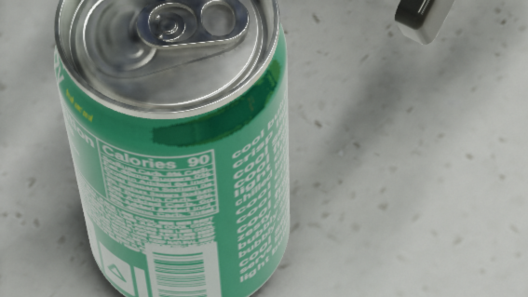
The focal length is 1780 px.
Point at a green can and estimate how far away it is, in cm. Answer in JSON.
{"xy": [217, 80], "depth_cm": 42.1}
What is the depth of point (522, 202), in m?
0.524
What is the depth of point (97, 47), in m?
0.427
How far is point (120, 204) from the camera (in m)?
0.450
